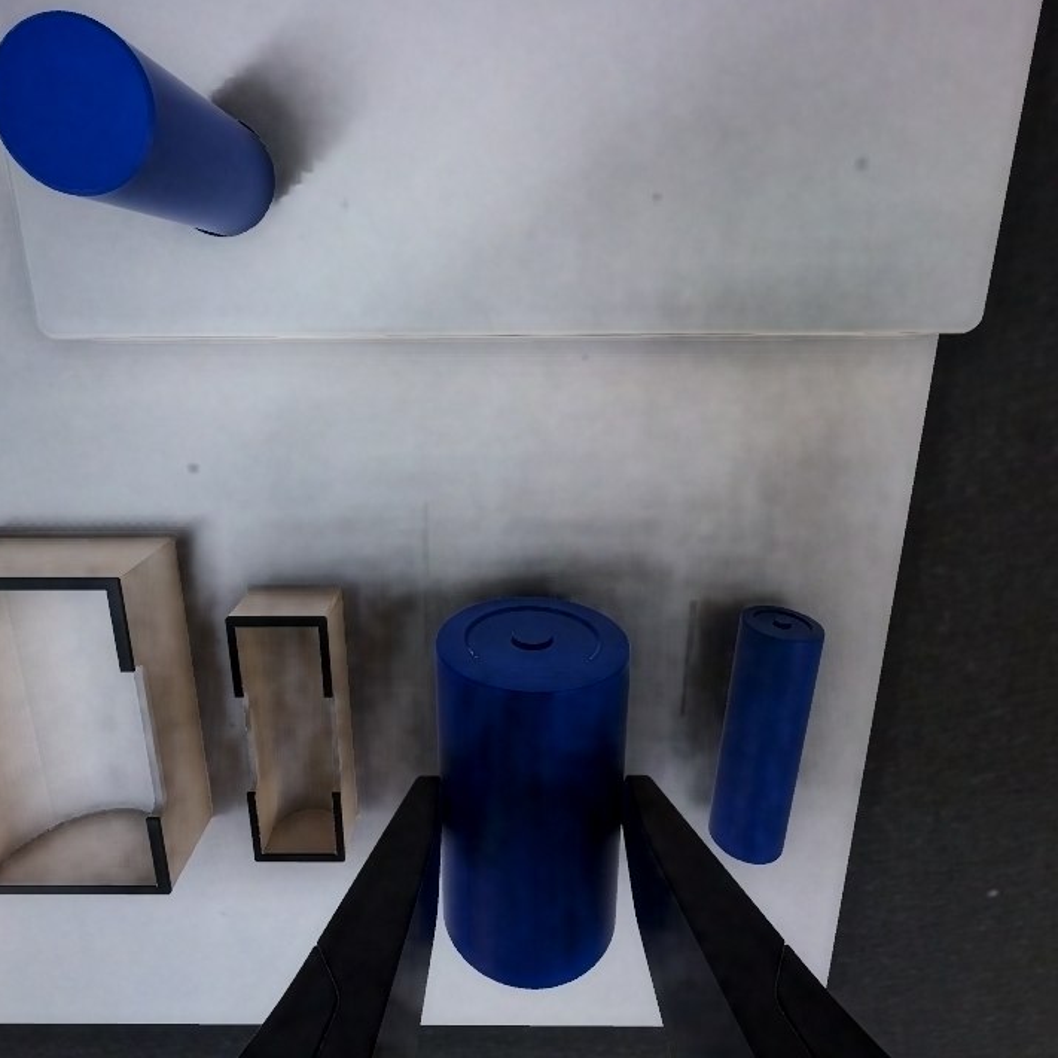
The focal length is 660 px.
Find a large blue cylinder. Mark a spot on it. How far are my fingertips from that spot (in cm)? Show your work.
Where the fingertips would meet: at (520, 796), depth ≈ 11.6 cm
Large blue cylinder: at (505, 758), depth ≈ 10.0 cm
Ahead = object depth - fingertip depth = 10.0 - 11.6 = -1.6 cm
Right of the fingertips ≈ -0.3 cm
Down from the fingertips ≈ -1.3 cm
Distance = √(ahead² + right² + down²) = √((-1.6)² + (-0.3)² + (-1.3)²) = 2.1 cm
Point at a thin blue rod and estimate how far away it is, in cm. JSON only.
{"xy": [777, 651], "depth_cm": 11.8}
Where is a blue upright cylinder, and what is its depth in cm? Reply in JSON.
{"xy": [159, 149], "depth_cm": 6.6}
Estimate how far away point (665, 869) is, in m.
0.092
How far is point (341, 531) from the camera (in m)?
0.128
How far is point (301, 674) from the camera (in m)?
0.136
